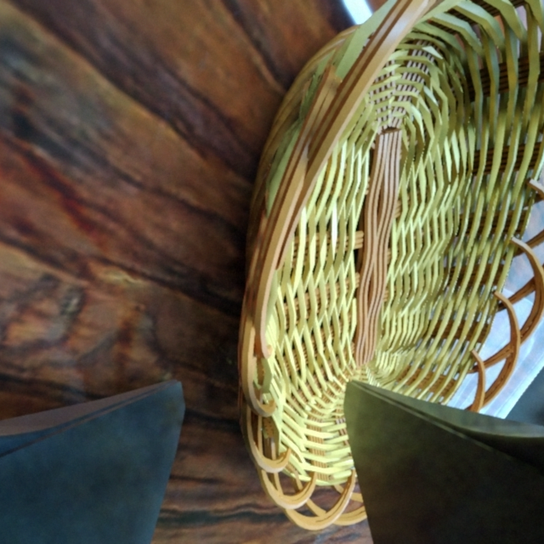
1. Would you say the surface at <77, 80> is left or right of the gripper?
Left
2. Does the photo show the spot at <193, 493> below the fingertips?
Yes
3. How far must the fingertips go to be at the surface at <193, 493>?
Approx. 9.6 cm
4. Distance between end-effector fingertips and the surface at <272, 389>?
Approx. 1.9 cm
